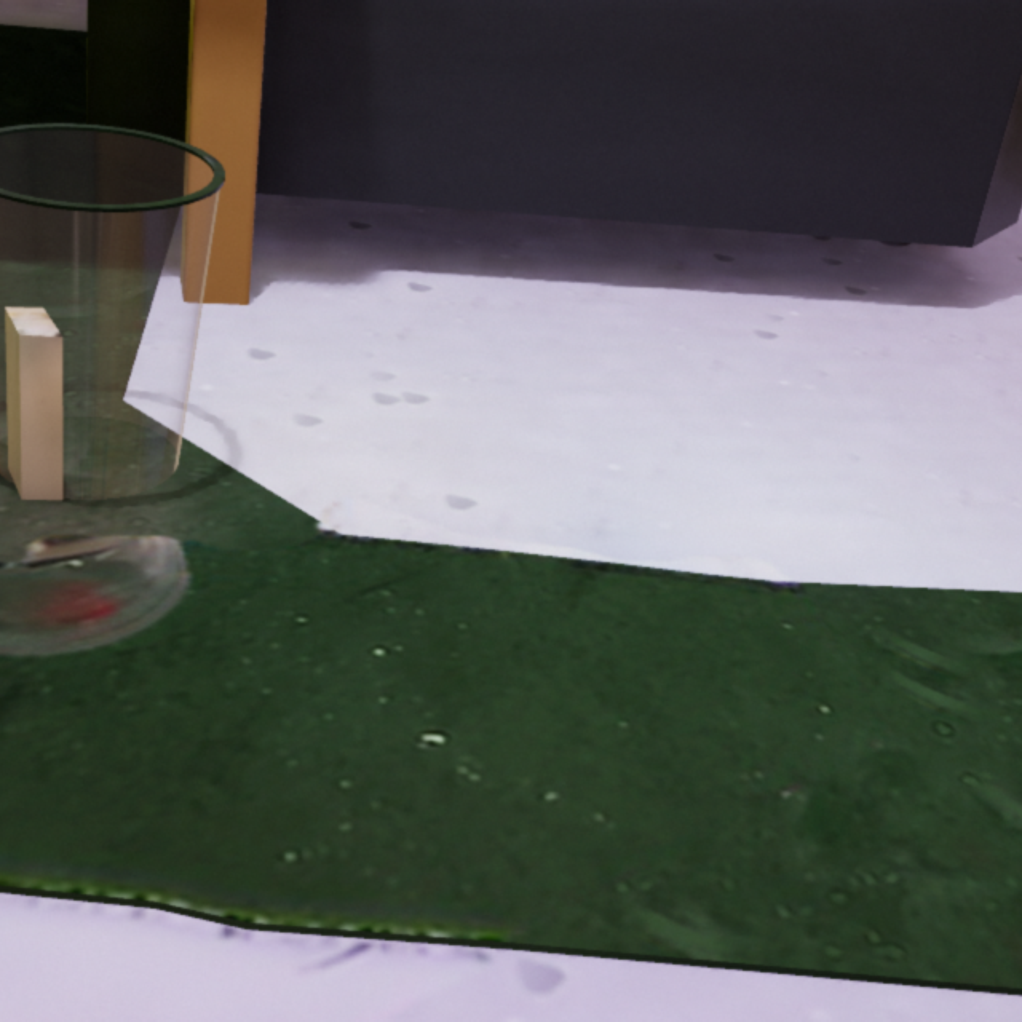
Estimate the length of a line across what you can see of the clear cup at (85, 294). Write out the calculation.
Real span: about 16.2 cm
Edge pixels: (85, 124), (85, 499)
Apparent span = 499 - 124 = 375 px
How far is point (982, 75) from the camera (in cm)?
95.1
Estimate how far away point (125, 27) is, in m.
0.89
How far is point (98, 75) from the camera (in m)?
0.92
